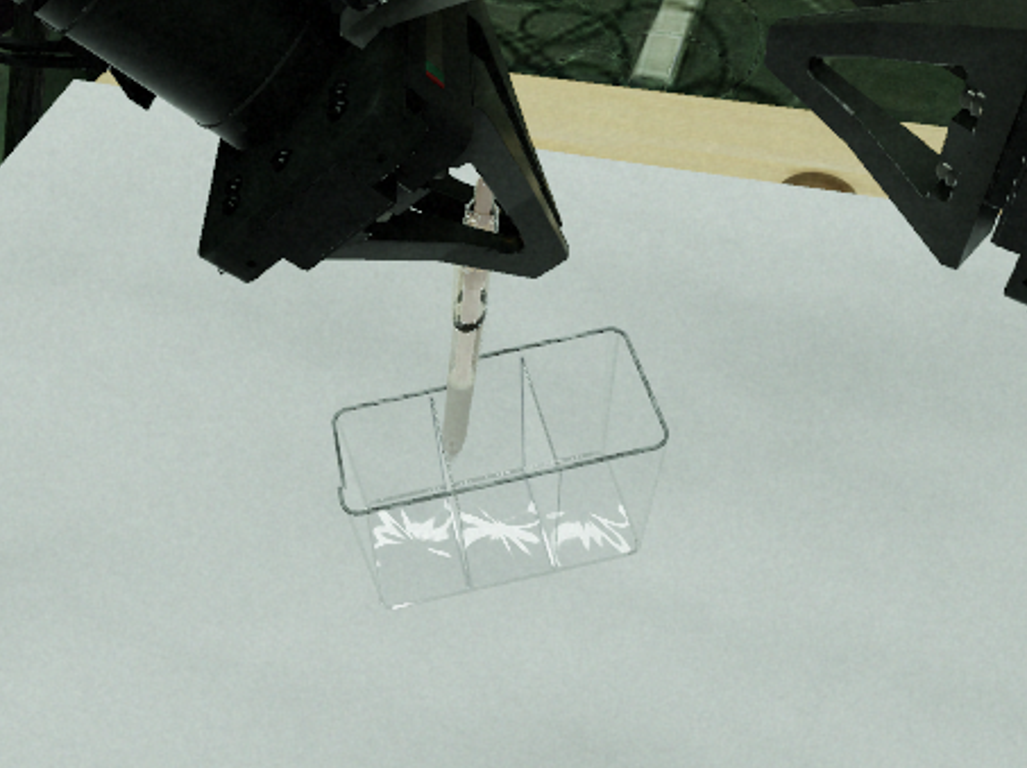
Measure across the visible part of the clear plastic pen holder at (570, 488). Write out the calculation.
Actual size ≈ 13.8 cm
Edge pixels: (340, 504), (668, 429)
Size in the image = √((668 − 340)² + (504 − 429)²) = 336 px
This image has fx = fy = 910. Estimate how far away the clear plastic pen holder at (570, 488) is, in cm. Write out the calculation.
Distance from the camera = focal length × actual size / size in the image = 910 × 13.8 / 336 = 37.4 cm
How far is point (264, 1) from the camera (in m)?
0.189
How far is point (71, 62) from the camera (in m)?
0.231
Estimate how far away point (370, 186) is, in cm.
19.3
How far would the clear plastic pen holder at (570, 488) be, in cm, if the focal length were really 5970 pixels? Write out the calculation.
Distance from the camera = focal length × actual size / size in the image = 5970 × 13.8 / 336 = 245.2 cm
